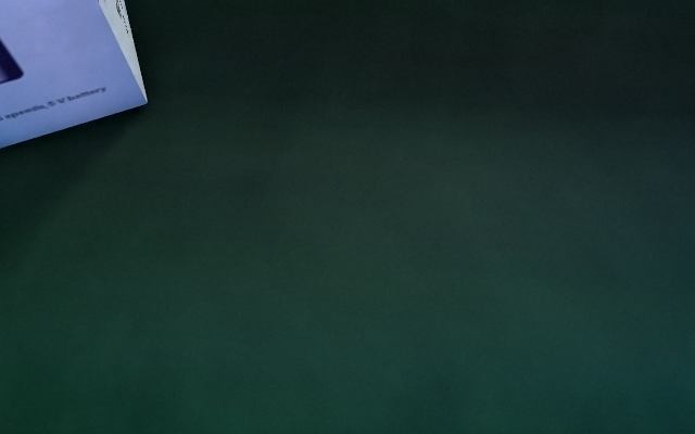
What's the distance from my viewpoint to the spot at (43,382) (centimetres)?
18.9 cm
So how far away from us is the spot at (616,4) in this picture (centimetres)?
24.7 cm
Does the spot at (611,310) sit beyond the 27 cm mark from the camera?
no
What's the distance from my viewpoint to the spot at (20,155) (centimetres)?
21.5 cm
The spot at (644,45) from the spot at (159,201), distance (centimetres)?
15.7 cm
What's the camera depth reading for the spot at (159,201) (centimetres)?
21.1 cm
